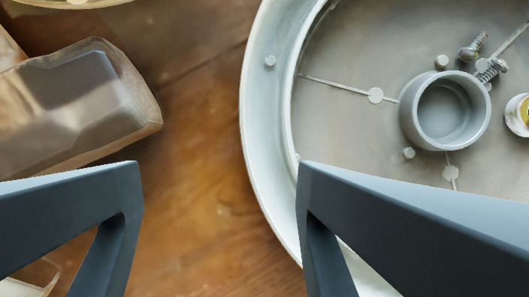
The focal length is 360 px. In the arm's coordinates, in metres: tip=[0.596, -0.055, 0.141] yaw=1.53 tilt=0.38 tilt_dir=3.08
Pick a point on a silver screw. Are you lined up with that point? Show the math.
Silver screw: at (503, 67)
Spot straight below the gripper: (228, 158)
Gap right in the picture ≈ 0.129 m
Gap up in the picture ≈ 0.043 m
Picture right, in the arm's axes = (cos(yaw), sin(yaw)) = (cos(1.53), sin(1.53)) = (0.041, 0.999)
Picture up, in the arm's axes = (-sin(yaw), cos(yaw)) = (-0.999, 0.041)
Move = gap right · picture right + gap up · picture up = 0.129 · (0.041, 0.999) + 0.043 · (-0.999, 0.041) = (-0.038, 0.131) m
Target = tip + move = (0.596, -0.055) + (-0.038, 0.131) = (0.558, 0.076) m
Distance to move = √((-0.038)² + 0.131²) = 0.136 m
Lined up (within 0.02 m)? 0.136 ≥ 0.02, so no
